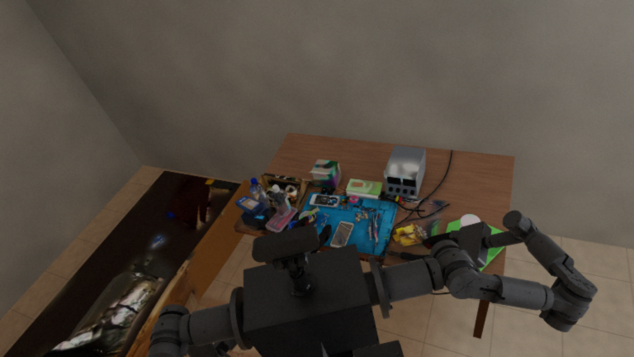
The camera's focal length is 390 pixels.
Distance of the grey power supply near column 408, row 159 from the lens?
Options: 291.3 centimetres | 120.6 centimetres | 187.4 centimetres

187.4 centimetres

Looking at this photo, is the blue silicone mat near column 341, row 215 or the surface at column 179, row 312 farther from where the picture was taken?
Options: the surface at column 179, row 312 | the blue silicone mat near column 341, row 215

the blue silicone mat near column 341, row 215

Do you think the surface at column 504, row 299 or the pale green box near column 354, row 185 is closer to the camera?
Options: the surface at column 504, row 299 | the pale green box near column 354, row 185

the surface at column 504, row 299

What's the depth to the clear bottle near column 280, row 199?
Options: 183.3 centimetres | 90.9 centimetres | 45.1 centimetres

183.3 centimetres

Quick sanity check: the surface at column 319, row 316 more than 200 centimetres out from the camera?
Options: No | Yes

No

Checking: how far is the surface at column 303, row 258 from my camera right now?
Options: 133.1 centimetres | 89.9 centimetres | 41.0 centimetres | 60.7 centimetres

89.9 centimetres

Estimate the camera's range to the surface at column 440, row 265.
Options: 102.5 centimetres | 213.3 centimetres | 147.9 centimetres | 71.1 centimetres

102.5 centimetres

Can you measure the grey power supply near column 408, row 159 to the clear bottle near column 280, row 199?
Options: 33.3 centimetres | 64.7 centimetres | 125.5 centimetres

64.7 centimetres

